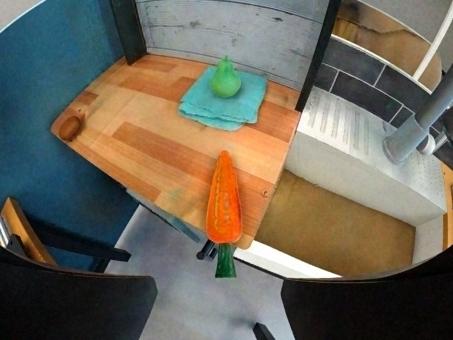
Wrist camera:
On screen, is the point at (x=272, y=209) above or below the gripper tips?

above

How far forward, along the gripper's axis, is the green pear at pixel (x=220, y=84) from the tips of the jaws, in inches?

7.2

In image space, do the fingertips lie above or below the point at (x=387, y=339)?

above

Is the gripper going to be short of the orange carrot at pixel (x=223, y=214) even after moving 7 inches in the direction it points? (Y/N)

N

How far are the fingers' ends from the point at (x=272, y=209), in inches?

8.6

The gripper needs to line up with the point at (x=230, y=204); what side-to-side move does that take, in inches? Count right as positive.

0.3

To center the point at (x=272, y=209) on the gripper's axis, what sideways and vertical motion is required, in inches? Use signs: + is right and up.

2.9, -2.1

